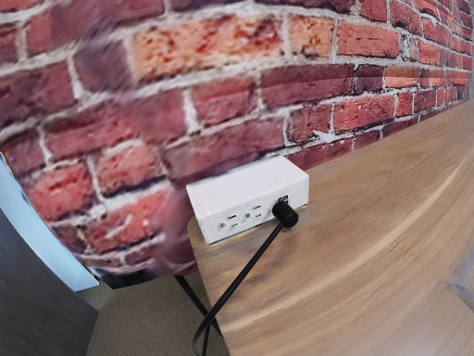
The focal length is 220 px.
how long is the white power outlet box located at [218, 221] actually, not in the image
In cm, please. 13.7 centimeters
